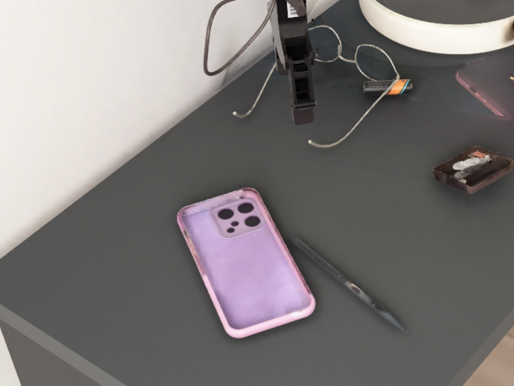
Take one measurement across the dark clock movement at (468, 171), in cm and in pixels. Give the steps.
Real span ≈ 5.8 cm
Edge pixels: (446, 184), (501, 154)
Apparent span = √((501 − 446)² + (184 − 154)²) = 63 px
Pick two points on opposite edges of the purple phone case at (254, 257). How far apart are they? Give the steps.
Real span ≈ 8.0 cm
Edge pixels: (203, 280), (285, 244)
Apparent span = √((285 − 203)² + (280 − 244)²) = 90 px
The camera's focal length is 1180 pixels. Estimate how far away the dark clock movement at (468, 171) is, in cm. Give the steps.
Distance from the camera = focal length × real span ÷ apparent span = 1180 × 5.8 ÷ 63 = 108.6 cm
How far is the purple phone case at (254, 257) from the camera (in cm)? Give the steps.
Distance from the camera = focal length × real span ÷ apparent span = 1180 × 8.0 ÷ 90 = 104.9 cm
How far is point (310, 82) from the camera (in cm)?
102.0
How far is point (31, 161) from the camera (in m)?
1.04
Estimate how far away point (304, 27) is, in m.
1.01
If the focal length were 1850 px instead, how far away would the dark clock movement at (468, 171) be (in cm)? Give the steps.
Distance from the camera = focal length × real span ÷ apparent span = 1850 × 5.8 ÷ 63 = 170.3 cm
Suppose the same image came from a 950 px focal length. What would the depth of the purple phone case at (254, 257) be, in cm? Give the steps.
Distance from the camera = focal length × real span ÷ apparent span = 950 × 8.0 ÷ 90 = 84.4 cm
